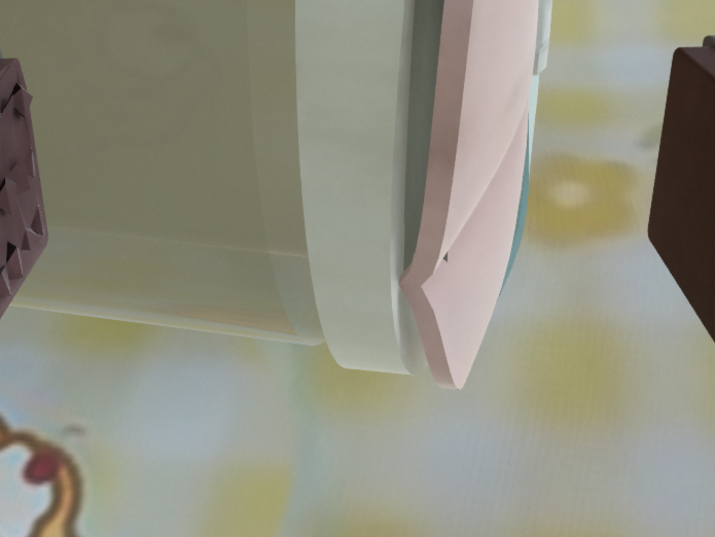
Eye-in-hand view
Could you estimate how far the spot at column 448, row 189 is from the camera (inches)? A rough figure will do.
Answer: 4 in.
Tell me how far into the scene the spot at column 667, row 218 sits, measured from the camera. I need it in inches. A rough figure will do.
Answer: 4 in.
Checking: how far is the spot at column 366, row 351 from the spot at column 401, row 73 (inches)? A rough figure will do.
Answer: 2 in.
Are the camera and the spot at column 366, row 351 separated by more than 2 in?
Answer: Yes.
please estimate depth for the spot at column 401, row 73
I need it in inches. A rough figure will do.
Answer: 4 in.
